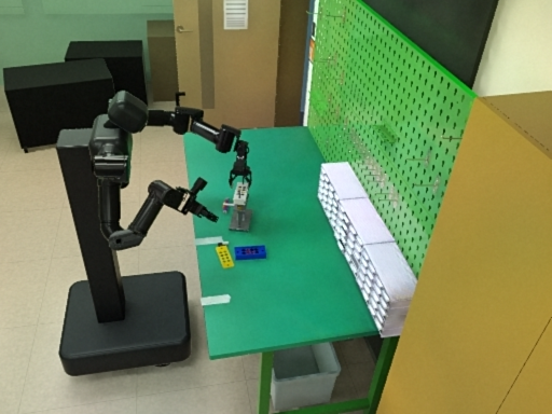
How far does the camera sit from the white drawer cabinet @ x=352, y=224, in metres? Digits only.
2.29
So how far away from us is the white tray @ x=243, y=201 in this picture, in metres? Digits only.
2.44
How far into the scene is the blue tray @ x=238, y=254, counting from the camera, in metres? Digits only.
2.36
